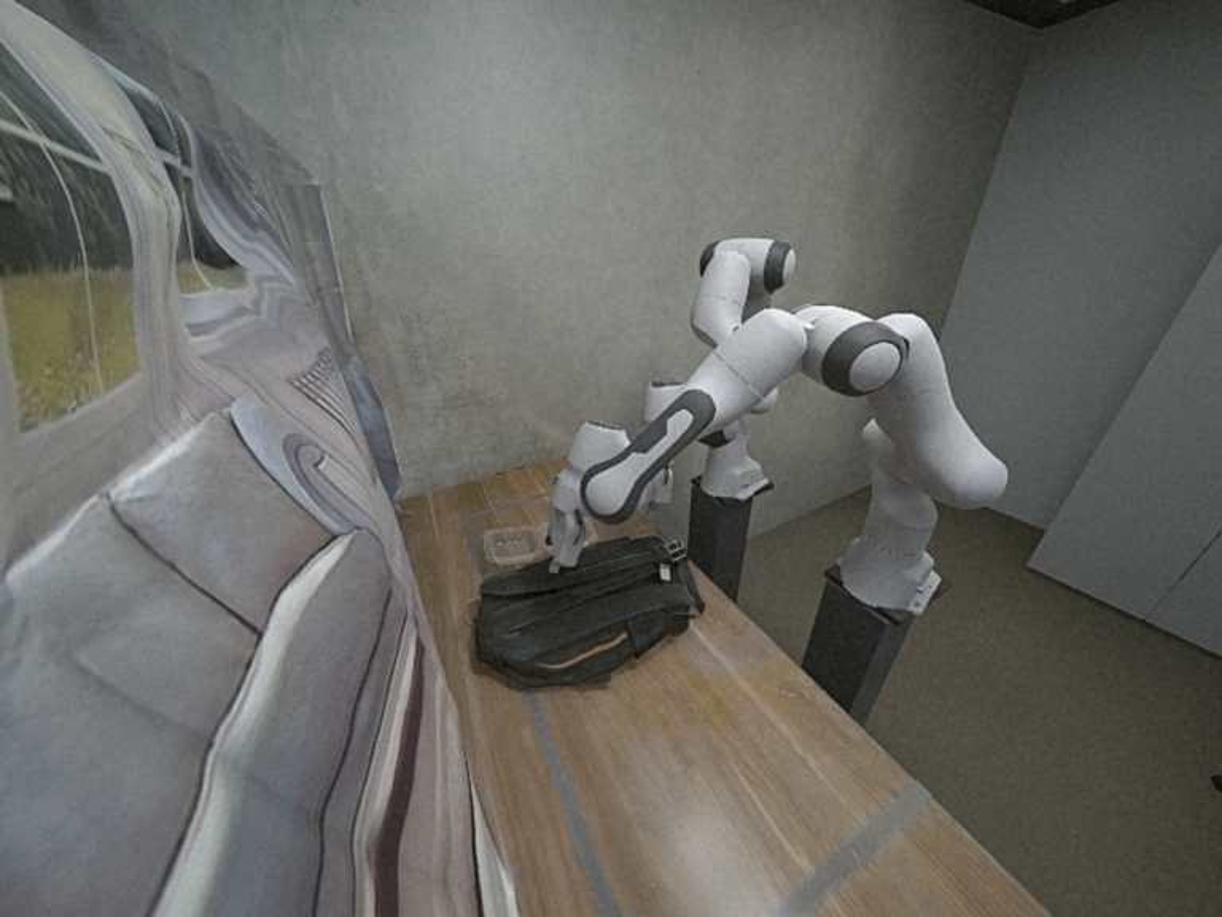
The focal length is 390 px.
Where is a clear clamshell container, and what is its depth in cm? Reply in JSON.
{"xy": [509, 551], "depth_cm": 105.4}
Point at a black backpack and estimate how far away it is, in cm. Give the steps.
Location: (622, 602)
Endpoints: (474, 653), (695, 581)
Apparent size = √((695 - 474)² + (653 - 581)²) = 232 px
True size ≈ 48.3 cm
Distance from the camera = focal length × true size / apparent size = 390 × 48.3 / 232 = 81.2 cm
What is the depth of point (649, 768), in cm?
61.3
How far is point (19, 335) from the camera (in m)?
0.17
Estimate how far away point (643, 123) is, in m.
1.24
